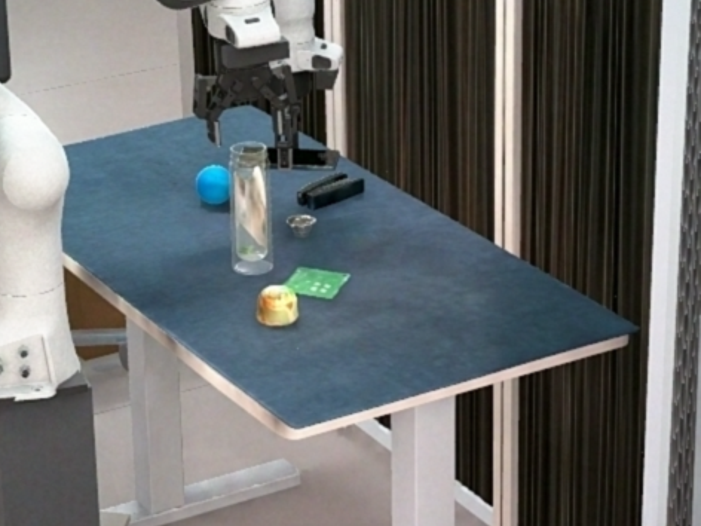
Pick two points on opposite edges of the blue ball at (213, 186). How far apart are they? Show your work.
True size ≈ 6.0 cm
Endpoints: (213, 166), (213, 203)
Size in the image = 203 - 166 = 37 px
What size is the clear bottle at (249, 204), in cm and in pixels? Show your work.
True size ≈ 20.8 cm
Endpoints: (248, 141), (252, 274)
Size in the image = sqrt((252 - 248)^2 + (274 - 141)^2) = 133 px
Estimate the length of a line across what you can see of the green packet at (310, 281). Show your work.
True size ≈ 8.2 cm
Endpoints: (289, 279), (341, 286)
Size in the image = sqrt((341 - 289)^2 + (286 - 279)^2) = 52 px
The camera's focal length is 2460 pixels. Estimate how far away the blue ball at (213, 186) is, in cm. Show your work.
Depth = focal length * true size / size in the image = 2460 * 6.0 / 37 = 398.9 cm
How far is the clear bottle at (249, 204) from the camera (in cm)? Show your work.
Depth = focal length * true size / size in the image = 2460 * 20.8 / 133 = 384.7 cm
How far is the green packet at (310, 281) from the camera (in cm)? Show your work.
Depth = focal length * true size / size in the image = 2460 * 8.2 / 52 = 387.9 cm
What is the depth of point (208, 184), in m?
4.06
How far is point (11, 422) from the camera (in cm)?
345.3
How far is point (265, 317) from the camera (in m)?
3.64
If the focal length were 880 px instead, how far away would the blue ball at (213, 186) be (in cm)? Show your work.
Depth = focal length * true size / size in the image = 880 * 6.0 / 37 = 142.7 cm
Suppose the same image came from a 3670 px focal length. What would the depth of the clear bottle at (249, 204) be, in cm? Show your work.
Depth = focal length * true size / size in the image = 3670 * 20.8 / 133 = 574.0 cm
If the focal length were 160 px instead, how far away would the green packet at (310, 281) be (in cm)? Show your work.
Depth = focal length * true size / size in the image = 160 * 8.2 / 52 = 25.2 cm
